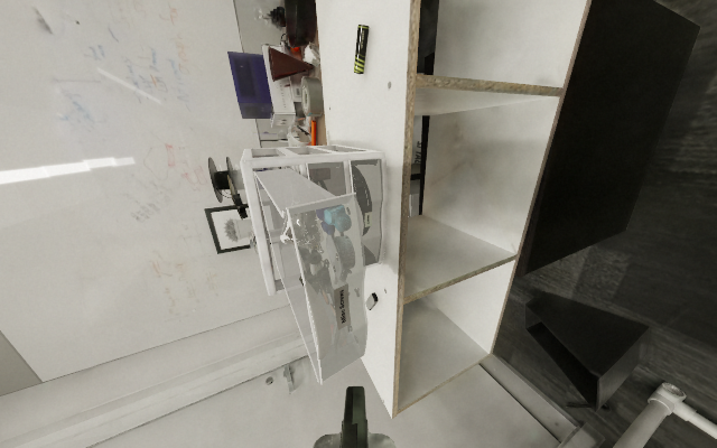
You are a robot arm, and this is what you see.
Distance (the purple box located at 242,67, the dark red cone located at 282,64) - 0.16 m
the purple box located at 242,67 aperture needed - 0.11 m
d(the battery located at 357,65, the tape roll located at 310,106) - 0.45 m
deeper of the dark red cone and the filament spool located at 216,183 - the filament spool
